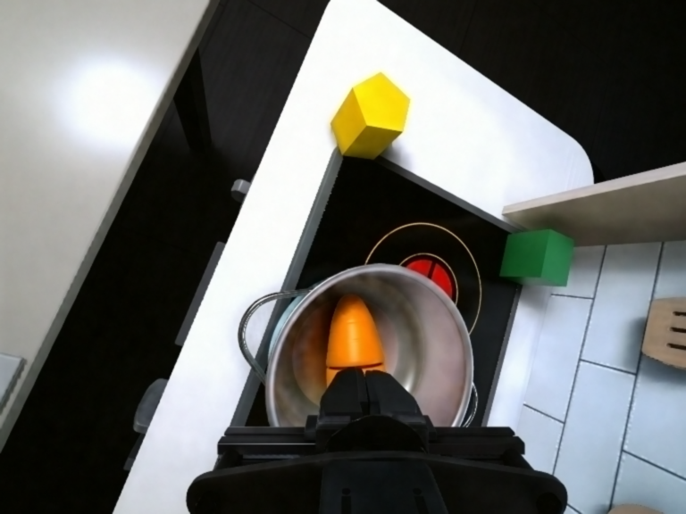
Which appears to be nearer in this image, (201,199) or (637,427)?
(637,427)

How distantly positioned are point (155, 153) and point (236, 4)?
404 millimetres

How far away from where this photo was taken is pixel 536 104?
1.06 m

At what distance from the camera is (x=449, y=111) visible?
0.27 m

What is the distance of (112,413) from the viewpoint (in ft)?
2.12

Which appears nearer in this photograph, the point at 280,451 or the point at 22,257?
the point at 280,451

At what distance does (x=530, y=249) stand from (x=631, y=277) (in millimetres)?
73

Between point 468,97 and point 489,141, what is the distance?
0.04 metres

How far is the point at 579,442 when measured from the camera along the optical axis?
0.23 metres

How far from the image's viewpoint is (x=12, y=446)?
0.59 meters

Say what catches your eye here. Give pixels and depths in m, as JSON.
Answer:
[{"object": "orange toy carrot", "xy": [358, 352], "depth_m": 0.188}, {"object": "green block", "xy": [531, 248], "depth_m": 0.250}, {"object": "yellow block", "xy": [370, 119], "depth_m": 0.192}]

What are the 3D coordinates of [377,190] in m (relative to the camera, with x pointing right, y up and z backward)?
(0.025, 0.049, -0.237)

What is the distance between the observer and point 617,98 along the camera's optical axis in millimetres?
1197

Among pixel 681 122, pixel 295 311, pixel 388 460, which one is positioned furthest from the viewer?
pixel 681 122

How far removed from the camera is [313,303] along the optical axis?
0.22 meters

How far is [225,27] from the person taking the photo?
0.75m

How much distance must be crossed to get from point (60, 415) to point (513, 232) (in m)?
0.83

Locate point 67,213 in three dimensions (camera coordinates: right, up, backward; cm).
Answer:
(-23.8, 3.7, -27.9)
